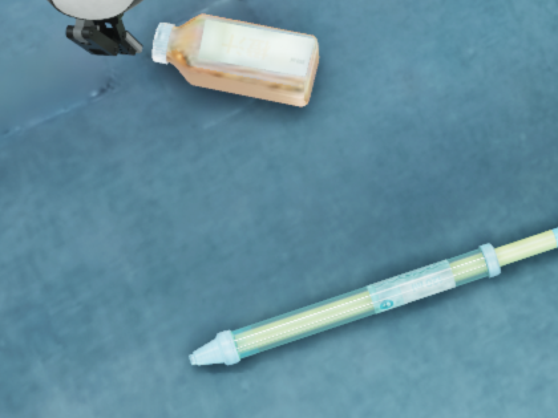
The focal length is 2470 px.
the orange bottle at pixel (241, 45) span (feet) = 0.5
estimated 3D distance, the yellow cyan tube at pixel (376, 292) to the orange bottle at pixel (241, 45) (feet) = 0.9
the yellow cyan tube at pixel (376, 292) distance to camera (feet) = 7.7
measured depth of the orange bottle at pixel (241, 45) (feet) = 7.8
